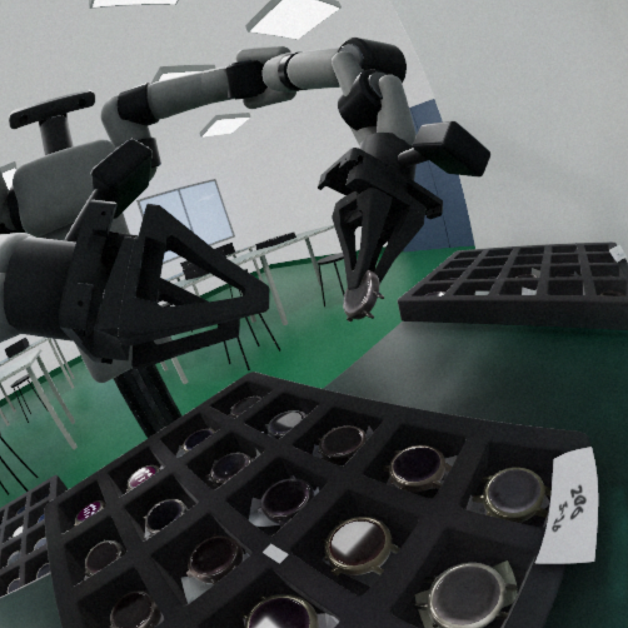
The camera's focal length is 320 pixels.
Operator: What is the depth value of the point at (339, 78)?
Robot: 26.3 cm
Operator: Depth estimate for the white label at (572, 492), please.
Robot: 11.2 cm
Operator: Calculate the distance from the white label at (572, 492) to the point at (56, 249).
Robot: 30.1 cm
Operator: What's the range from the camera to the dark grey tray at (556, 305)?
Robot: 31.6 cm
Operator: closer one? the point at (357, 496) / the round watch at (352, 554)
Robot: The round watch at (352, 554)
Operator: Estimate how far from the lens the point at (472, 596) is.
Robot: 9.8 cm
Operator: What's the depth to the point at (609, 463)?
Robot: 14.1 cm
